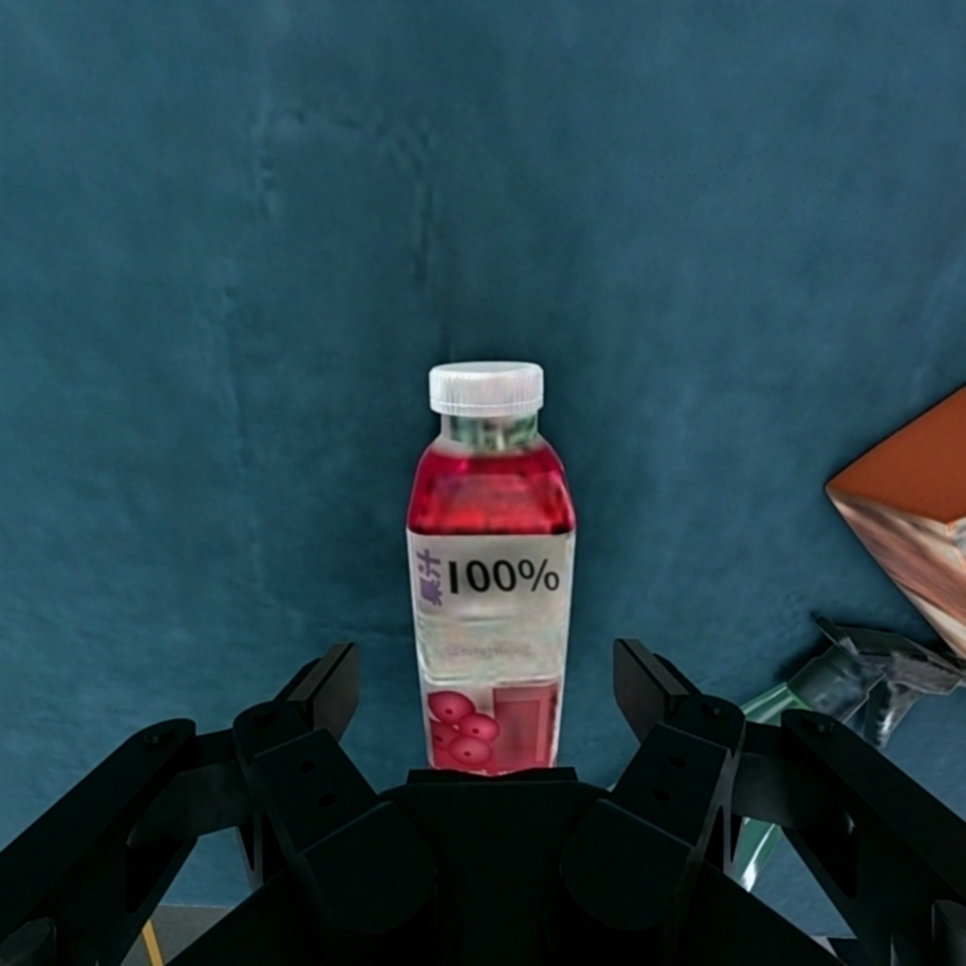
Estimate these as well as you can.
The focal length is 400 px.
Input: Is the spot at pixel (248, 689) within a radius of 0.081m around the gripper fingertips? True or false?
Output: False.
Input: find the forward offset of the spot at pixel (874, 620) from the fingertips along the gripper's pointing direction
A rough figure will do.
Output: 0.07m.
Input: In the approach direction, what's the distance between the fingertips and the spot at pixel (622, 406)? A rough figure will do.
Output: 0.03m.
Input: Would lining up on the spot at pixel (874, 620) mean heading right? True or false?
Output: True.
Input: The spot at pixel (622, 406): lateral and vertical shift needed to align the TCP? A rough figure will do.
Output: Right: 0.06m, up: 0.09m.
